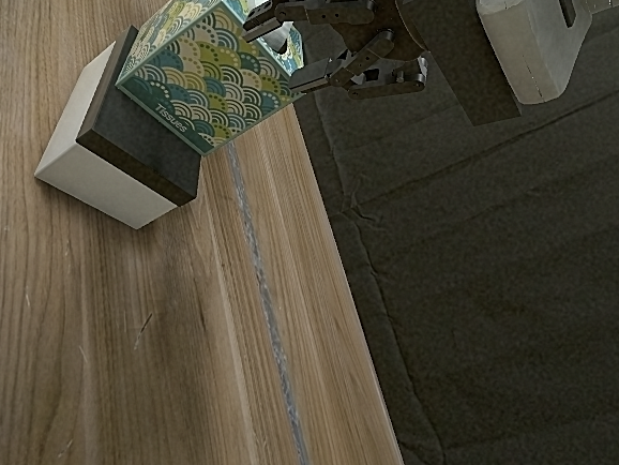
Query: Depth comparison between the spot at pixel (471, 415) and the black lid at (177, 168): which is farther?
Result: the spot at pixel (471, 415)
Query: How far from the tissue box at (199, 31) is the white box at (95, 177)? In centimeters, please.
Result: 15.5 cm
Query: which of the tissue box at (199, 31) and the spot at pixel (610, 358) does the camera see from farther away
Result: the spot at pixel (610, 358)
